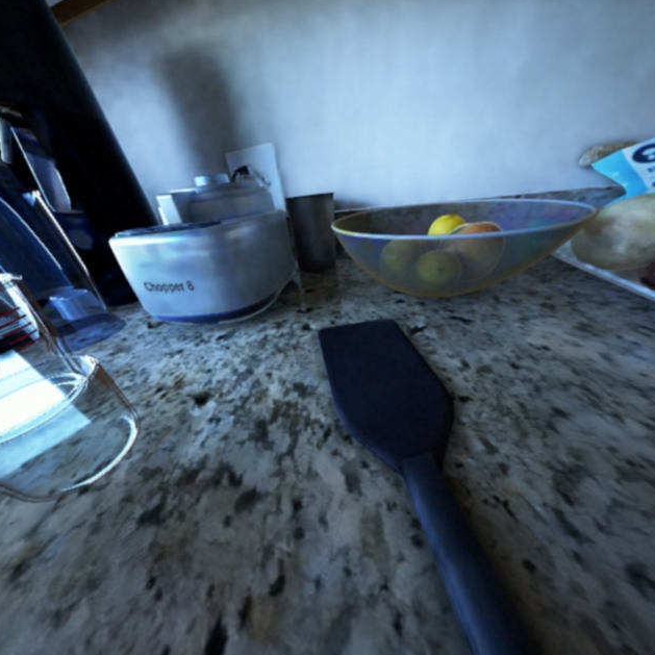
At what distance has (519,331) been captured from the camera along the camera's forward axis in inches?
9.11

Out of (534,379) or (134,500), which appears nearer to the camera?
(134,500)

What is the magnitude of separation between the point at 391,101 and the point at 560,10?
0.22 m

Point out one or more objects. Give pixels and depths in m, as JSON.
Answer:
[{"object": "dark cup", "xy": [317, 226], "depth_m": 0.419}, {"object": "clear glass fruit bowl", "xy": [391, 242], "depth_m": 0.213}, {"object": "black spatula", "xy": [399, 409], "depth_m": 0.162}, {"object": "clear tumbler", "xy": [79, 418], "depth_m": 0.126}]

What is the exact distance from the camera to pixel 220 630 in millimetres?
90

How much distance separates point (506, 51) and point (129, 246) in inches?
22.82

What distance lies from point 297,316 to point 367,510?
0.23 m

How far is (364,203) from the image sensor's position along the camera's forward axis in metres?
0.47

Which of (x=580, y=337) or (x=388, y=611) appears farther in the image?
(x=580, y=337)

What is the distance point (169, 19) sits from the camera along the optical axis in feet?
1.30

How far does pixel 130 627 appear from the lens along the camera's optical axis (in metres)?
0.09

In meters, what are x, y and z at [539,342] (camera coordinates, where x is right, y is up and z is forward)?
(0.208, -0.014, 0.215)

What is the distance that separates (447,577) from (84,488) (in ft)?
0.71

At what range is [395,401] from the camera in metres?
0.17

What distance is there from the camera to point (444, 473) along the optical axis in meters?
0.13

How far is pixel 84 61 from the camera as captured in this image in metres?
0.47

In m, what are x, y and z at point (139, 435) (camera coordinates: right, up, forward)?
(-0.149, -0.086, 0.173)

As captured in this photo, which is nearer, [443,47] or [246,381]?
[246,381]
